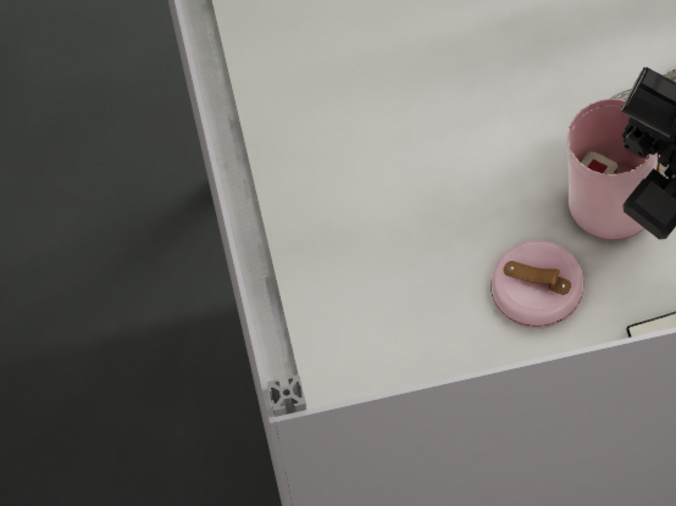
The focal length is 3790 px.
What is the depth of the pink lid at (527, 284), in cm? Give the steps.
Actual size ≈ 11.0 cm
Edges: (490, 284), (584, 284)
Apparent size = 584 − 490 = 94 px
Distance from the camera = focal length × actual size / apparent size = 3790 × 11.0 / 94 = 443.5 cm
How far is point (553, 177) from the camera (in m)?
4.556
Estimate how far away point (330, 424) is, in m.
3.427
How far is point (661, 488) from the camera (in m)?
3.700
